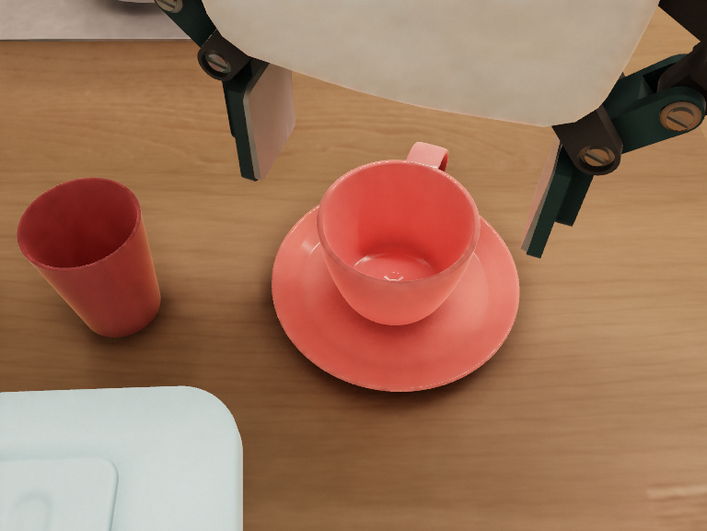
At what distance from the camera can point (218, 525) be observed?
0.130 metres

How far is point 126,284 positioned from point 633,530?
193 mm

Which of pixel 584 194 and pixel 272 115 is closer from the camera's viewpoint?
pixel 584 194

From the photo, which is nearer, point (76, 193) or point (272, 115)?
point (272, 115)

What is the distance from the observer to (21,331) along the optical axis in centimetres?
26.7

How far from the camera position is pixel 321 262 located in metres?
0.281

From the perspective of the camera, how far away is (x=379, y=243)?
28.2cm

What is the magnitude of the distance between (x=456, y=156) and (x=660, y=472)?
0.165m

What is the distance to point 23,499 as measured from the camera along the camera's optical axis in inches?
5.03

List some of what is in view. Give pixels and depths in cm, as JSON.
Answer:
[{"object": "red teacup", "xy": [423, 220], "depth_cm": 27.3}, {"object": "red cup", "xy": [74, 241], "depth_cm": 25.8}]

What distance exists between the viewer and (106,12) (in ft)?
1.278

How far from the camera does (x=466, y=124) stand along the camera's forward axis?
1.107 feet

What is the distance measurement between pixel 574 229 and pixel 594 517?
0.126 meters

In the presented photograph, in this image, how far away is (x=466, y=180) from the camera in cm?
31.5

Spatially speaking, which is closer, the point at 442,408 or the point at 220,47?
the point at 220,47

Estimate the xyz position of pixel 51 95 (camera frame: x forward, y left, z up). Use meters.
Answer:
(0.350, 0.158, 0.089)

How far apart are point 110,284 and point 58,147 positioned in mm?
129

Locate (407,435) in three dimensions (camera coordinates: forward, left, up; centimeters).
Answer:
(24.2, -1.9, -6.1)
